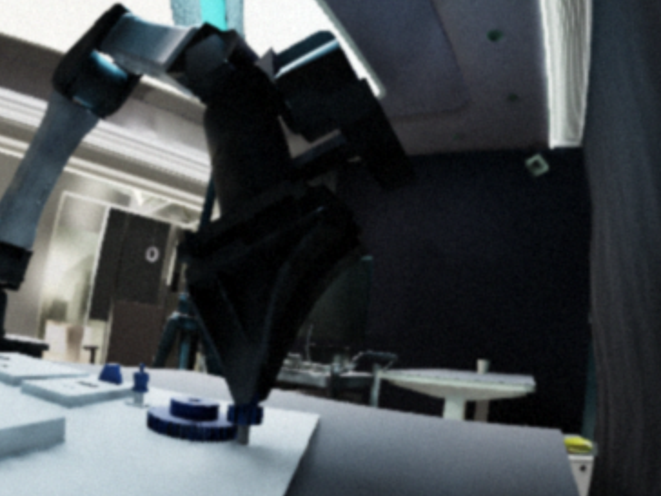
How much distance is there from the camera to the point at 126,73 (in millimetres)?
466

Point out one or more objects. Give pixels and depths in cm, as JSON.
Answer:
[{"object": "cart", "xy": [320, 360], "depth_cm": 148.0}, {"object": "large blue gear", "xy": [209, 426], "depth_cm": 22.4}, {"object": "table", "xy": [474, 384], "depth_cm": 134.4}]

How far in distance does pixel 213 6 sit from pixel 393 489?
68.7 centimetres

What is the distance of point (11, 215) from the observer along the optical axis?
411 mm

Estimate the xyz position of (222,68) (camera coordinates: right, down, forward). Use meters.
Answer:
(-0.078, -0.130, 0.275)

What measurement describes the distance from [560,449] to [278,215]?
29.5 centimetres

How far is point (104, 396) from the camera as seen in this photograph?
0.271 meters

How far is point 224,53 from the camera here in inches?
11.36

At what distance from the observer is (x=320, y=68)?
0.826 ft

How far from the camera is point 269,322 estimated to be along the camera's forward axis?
22.5cm

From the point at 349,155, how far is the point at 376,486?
0.197 m

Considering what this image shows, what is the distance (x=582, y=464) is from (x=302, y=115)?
4.448 feet

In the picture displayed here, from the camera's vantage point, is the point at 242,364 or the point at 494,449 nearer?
the point at 242,364

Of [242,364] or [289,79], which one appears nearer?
[242,364]

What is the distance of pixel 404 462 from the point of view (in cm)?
24.6

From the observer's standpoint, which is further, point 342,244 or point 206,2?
point 206,2

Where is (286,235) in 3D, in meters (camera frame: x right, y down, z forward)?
(-0.024, -0.007, 0.223)

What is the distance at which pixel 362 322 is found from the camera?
1393mm
